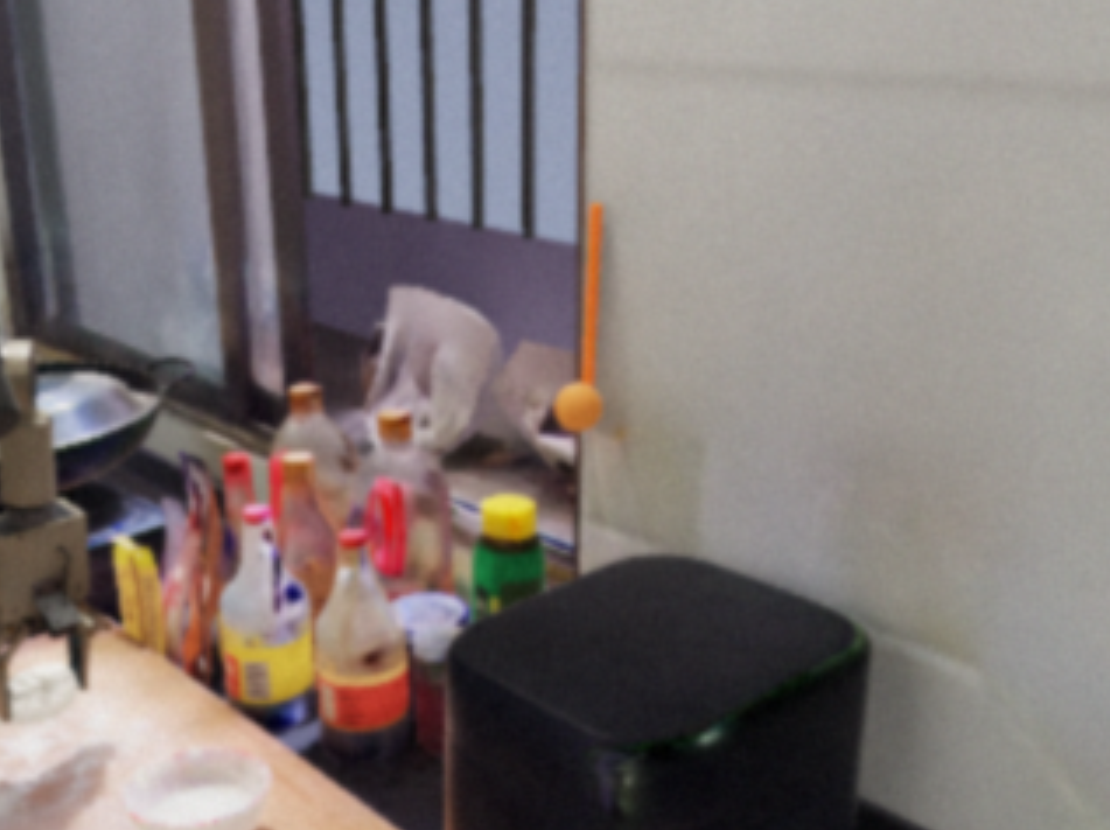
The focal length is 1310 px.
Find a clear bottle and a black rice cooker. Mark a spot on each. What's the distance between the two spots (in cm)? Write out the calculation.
Clear bottle: pixel (372, 723), depth ~ 123.6 cm
Black rice cooker: pixel (614, 786), depth ~ 86.3 cm
Gap in the image plane ~ 22.0 cm
Depth gap = 123.6 - 86.3 = 37.3 cm
Total distance = sqrt(gap in the image plane**2 + depth gap**2) = sqrt(22.0**2 + 37.3**2) = 43.3 cm
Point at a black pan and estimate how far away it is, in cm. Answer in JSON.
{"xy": [68, 471], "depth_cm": 143.2}
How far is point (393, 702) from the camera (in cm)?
124.5
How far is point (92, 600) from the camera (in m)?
1.514
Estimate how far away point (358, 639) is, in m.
1.208
